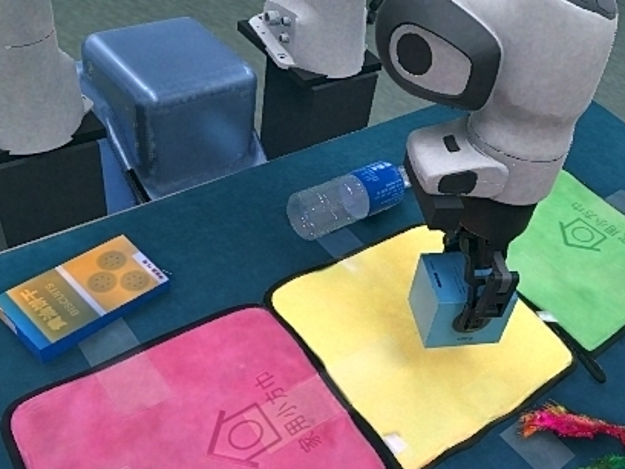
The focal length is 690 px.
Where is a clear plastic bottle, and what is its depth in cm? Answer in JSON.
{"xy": [351, 206], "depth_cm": 88.9}
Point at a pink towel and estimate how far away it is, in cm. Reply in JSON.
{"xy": [247, 428], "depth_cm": 68.9}
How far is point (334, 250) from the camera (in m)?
0.896
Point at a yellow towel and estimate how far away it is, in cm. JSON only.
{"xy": [454, 393], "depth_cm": 77.1}
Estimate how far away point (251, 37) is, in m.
1.205
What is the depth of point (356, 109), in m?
1.254
